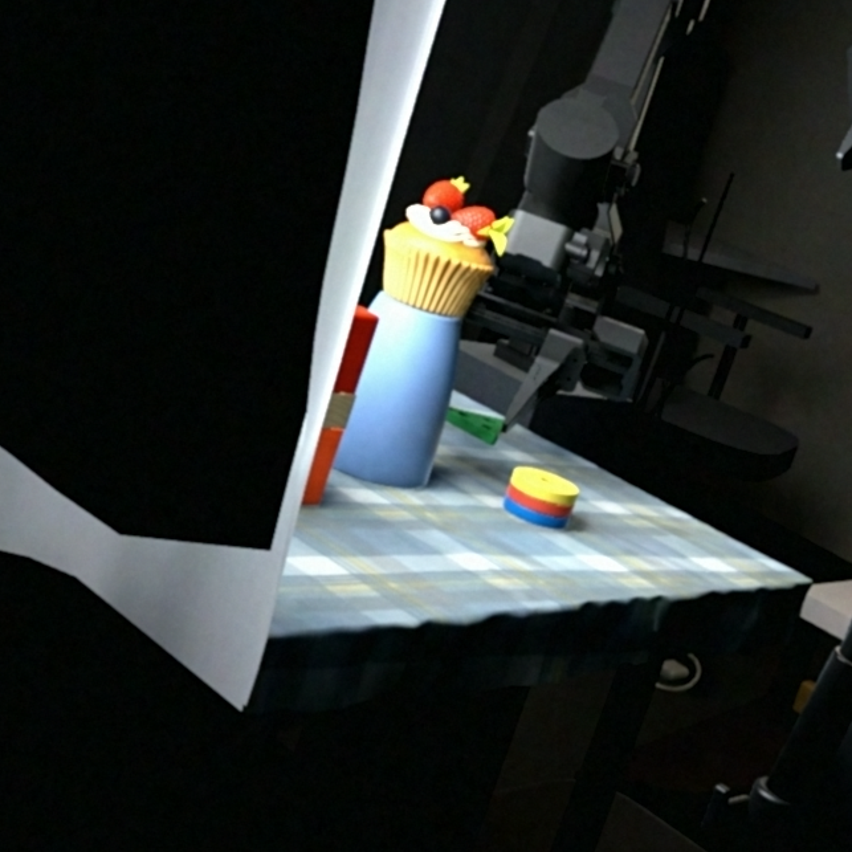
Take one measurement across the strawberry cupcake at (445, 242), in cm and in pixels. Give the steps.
True size ≈ 6.9 cm
Opposite edges: (403, 303), (469, 208)
Size in pixels = sqrt((469 - 403)^2 + (303 - 208)^2) = 116 px
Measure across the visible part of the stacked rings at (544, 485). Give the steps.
True size ≈ 4.3 cm
Opposite edges: (512, 475), (577, 497)
Size in pixels = sqrt((577 - 512)^2 + (497 - 475)^2) = 69 px
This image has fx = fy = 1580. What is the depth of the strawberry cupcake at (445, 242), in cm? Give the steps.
Distance = focal length * true size / size in pixels = 1580 * 6.9 / 116 = 94.0 cm
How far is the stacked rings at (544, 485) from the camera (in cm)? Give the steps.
Distance = focal length * true size / size in pixels = 1580 * 4.3 / 69 = 98.5 cm
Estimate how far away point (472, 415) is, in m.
1.059
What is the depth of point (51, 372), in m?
0.529
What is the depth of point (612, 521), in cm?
105.1
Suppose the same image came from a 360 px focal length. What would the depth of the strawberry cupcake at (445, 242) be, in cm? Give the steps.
Distance = focal length * true size / size in pixels = 360 * 6.9 / 116 = 21.4 cm
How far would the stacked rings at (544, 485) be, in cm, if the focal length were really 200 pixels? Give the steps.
Distance = focal length * true size / size in pixels = 200 * 4.3 / 69 = 12.5 cm
